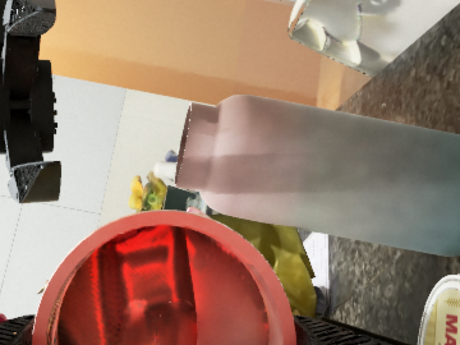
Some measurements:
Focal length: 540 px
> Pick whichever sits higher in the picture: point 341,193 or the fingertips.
point 341,193
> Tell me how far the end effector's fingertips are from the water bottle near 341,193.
245mm
